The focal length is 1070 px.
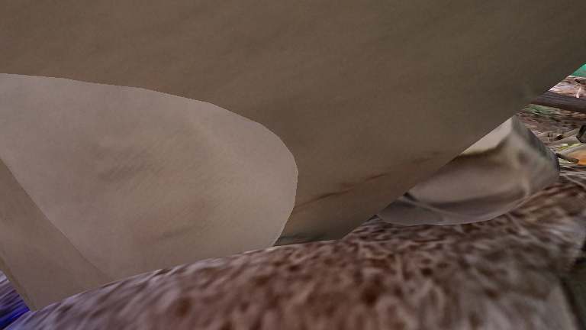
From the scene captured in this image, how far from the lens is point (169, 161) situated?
1.543 feet

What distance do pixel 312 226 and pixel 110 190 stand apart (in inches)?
4.99

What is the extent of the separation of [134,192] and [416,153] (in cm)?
13.8

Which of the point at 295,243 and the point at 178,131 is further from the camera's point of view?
the point at 295,243

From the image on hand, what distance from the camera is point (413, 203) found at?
570 millimetres

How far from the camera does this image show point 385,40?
0.439 metres

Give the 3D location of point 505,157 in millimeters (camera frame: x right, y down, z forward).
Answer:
(107, -4, 536)

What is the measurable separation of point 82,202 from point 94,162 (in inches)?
1.02

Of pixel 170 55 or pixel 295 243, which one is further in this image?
pixel 295 243

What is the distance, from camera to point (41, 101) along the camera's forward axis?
1.376 ft

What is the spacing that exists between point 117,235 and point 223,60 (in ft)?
0.385

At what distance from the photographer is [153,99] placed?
43.7 cm

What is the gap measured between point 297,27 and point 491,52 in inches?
3.74

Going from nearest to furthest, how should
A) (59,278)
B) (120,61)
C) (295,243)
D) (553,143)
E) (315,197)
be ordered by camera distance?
(120,61)
(59,278)
(315,197)
(295,243)
(553,143)

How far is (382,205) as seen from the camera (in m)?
0.557

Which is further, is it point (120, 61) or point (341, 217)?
point (341, 217)

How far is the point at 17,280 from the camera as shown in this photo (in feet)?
1.588

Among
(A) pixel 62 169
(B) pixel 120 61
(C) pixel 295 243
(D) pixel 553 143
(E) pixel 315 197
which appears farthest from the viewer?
(D) pixel 553 143

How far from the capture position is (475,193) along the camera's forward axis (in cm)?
55.3

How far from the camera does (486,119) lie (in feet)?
1.668

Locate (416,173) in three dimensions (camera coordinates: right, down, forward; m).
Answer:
(0.062, 0.004, 0.536)

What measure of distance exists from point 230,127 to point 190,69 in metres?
0.046

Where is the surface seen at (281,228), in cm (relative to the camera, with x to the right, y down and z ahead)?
(-0.6, 3.3, 55.2)
